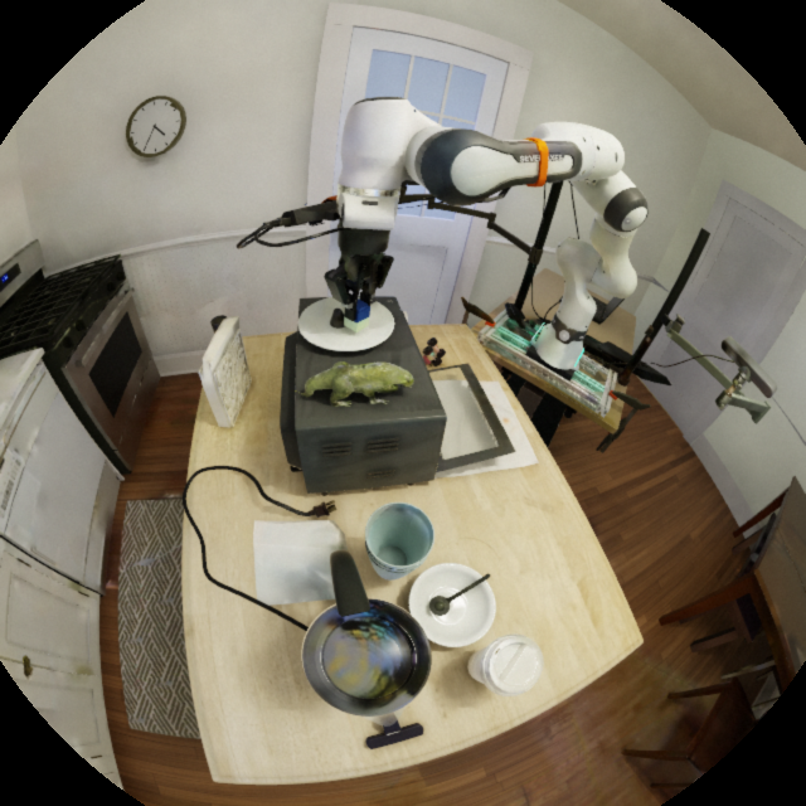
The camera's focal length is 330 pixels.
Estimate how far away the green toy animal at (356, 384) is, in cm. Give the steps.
True size ≈ 14.9 cm
Opposite edges: (306, 384), (412, 384)
Size in pixels = 412 - 306 = 106 px
Depth = focal length · true size / size in pixels = 330 · 14.9 / 106 = 46.4 cm
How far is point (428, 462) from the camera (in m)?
0.556
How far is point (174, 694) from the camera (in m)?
0.708
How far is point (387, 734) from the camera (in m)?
0.294
